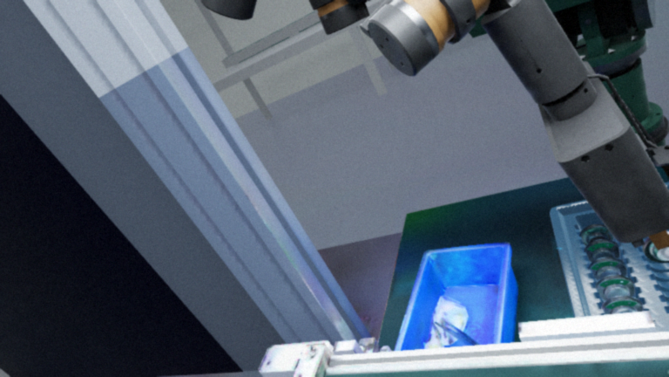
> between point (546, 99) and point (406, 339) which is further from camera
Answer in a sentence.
In this photo, of point (546, 99) and point (406, 339), the more distant one is point (406, 339).
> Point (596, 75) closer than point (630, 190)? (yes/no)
no
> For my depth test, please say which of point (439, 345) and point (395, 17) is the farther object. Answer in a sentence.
Seen from the camera, of point (439, 345) and point (395, 17) the further one is point (439, 345).
